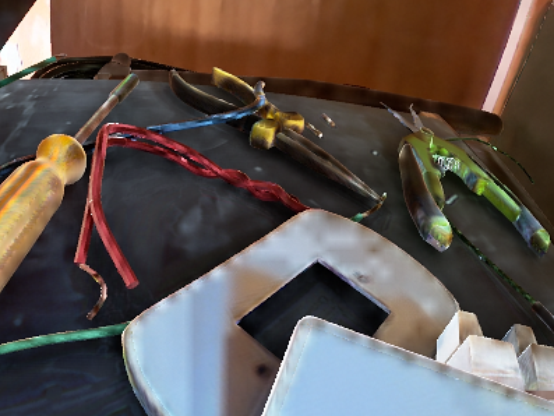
Query: the depth at point (6, 299) in metres? Leave out the unit.
Result: 0.139
Query: Need depth of the green snips at pixel (416, 164) from the camera. (Unit: metres) Leave out the unit.
Result: 0.248
Query: Report the depth value at the red wire at pixel (83, 253). (Unit: metres) Leave out the unit.
Result: 0.145
Query: Which sits further from the lens, the white cover plate at pixel (218, 388) or point (264, 296)?
Result: point (264, 296)
Query: Let me know the depth of point (406, 25). (Unit: metres) Leave out the unit.
Result: 0.604
Query: is point (366, 363) further away than 0.06 m from cam
True or false?
Result: true
Query: Given point (484, 81) and point (288, 131), return the one farther from the camera.
Result: point (484, 81)
